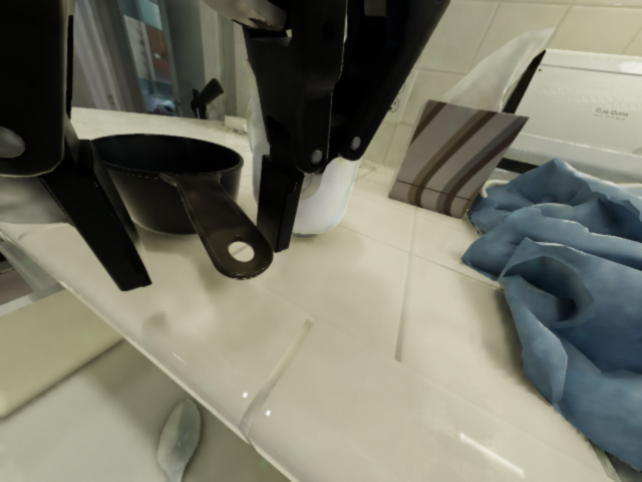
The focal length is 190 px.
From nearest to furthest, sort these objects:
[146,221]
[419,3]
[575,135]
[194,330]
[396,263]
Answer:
[419,3], [194,330], [146,221], [396,263], [575,135]

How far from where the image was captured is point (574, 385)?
0.292 feet

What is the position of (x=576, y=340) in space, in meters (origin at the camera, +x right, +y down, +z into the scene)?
(0.131, 0.051, 0.100)

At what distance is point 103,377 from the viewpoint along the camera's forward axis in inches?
7.85

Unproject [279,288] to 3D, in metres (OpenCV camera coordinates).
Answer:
(-0.024, 0.027, 0.111)

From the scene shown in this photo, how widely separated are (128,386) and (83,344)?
6.2cm

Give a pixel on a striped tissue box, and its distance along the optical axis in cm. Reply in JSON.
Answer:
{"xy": [437, 158], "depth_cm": 26.0}

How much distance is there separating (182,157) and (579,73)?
585mm

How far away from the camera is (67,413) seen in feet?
0.572

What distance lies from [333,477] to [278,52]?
11.5cm

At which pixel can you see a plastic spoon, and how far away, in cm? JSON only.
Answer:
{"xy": [172, 446], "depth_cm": 16.2}

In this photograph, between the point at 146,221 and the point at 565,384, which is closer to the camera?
the point at 565,384

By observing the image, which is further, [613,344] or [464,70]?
[464,70]

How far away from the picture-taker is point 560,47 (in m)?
0.366

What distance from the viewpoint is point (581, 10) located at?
1.121ft

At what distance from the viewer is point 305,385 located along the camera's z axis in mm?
73

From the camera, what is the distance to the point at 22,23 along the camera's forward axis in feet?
0.080

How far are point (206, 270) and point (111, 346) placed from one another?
0.230 meters

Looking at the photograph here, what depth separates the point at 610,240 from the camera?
134 millimetres
